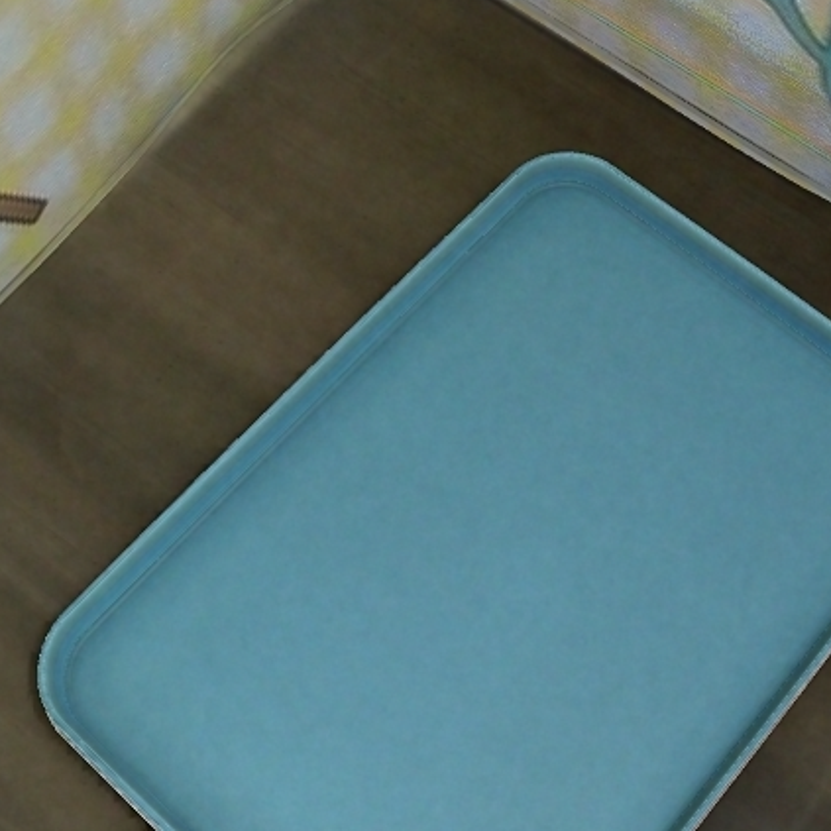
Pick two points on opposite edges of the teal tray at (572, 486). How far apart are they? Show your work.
Real size ≈ 21.9 cm
Edges: (306, 372), (722, 788)
Apparent size = √((722 − 306)² + (788 − 372)²) = 588 px
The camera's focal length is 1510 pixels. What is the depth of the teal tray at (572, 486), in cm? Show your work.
Distance from the camera = focal length × real size / apparent size = 1510 × 21.9 / 588 = 56.2 cm
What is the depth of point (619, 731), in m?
0.538
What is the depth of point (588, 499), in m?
0.576
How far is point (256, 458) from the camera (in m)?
0.577
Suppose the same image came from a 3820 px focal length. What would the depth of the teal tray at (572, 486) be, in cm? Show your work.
Distance from the camera = focal length × real size / apparent size = 3820 × 21.9 / 588 = 142.3 cm
